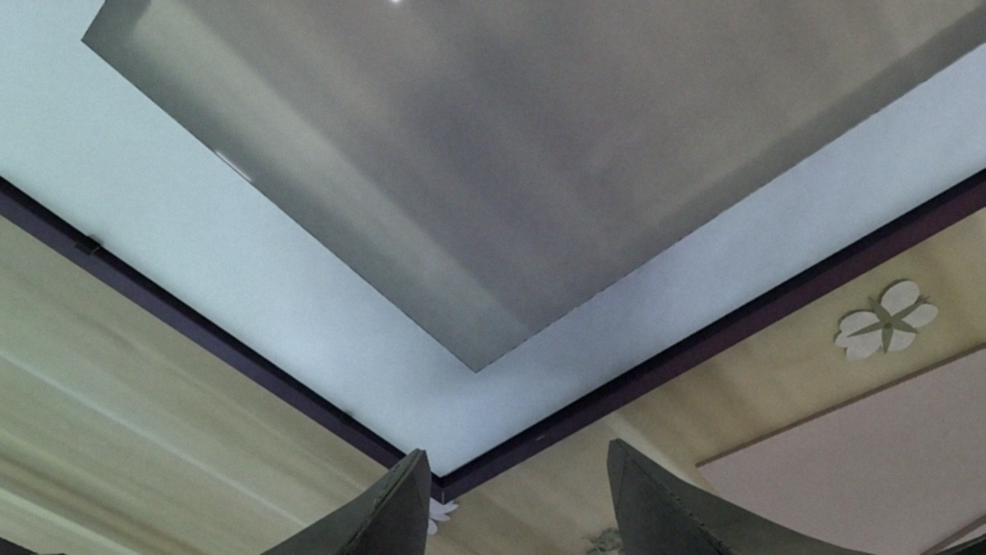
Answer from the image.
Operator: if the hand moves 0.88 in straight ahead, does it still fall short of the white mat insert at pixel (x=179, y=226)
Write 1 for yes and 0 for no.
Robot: 1
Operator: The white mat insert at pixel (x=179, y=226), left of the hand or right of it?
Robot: left
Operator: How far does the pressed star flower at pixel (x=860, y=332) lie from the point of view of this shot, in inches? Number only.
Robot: 7.8
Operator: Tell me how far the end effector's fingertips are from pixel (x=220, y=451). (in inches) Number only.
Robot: 6.9
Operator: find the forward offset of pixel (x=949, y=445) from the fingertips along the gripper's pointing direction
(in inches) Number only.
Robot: 2.1
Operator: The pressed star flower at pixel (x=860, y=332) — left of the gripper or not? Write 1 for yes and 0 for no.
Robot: 0
